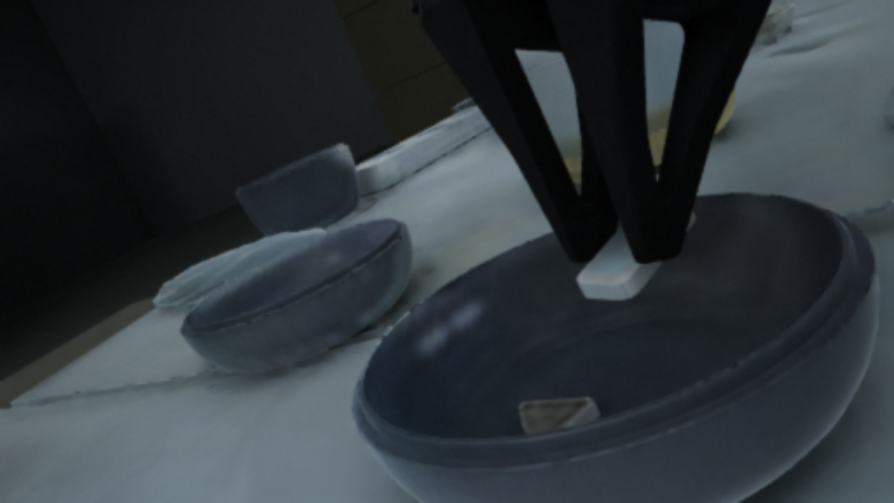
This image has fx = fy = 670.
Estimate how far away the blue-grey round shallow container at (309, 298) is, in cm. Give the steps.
Actual span: about 12.6 cm
Edges: (198, 354), (411, 247)
Span in pixels = sqrt((411 - 198)^2 + (354 - 247)^2) = 238 px
Depth = focal length * actual span / span in pixels = 670 * 12.6 / 238 = 35.5 cm
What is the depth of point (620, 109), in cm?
14.5
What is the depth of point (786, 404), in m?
0.124
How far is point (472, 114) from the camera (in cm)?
100.2
